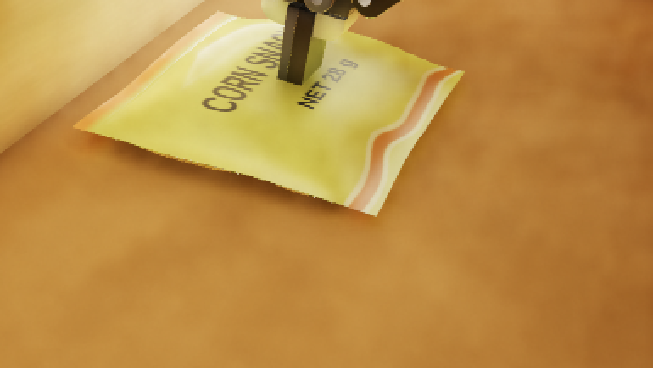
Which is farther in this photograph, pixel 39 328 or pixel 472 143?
pixel 472 143

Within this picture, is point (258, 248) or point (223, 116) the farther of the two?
point (223, 116)

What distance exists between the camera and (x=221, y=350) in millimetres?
282

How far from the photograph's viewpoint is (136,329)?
0.942ft

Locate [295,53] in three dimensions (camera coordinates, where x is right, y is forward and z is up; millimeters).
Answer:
(-12, 377, 51)

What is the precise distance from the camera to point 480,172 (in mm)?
370

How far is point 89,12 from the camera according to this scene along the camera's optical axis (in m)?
0.394

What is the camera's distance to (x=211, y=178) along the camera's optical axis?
14.01 inches

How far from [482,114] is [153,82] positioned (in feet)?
0.450

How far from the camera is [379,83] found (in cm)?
39.7

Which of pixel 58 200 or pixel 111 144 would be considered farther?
pixel 111 144

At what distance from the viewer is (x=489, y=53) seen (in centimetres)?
45.5

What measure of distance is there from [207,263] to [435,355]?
3.14 inches

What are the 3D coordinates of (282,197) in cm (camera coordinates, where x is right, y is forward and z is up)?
(-1.6, 34.8, -0.5)

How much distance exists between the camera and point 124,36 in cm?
42.5

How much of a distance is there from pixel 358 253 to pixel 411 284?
0.072ft

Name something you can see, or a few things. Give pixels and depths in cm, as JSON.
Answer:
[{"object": "snack packet", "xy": [199, 122], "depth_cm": 36.0}]

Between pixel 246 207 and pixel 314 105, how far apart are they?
54mm
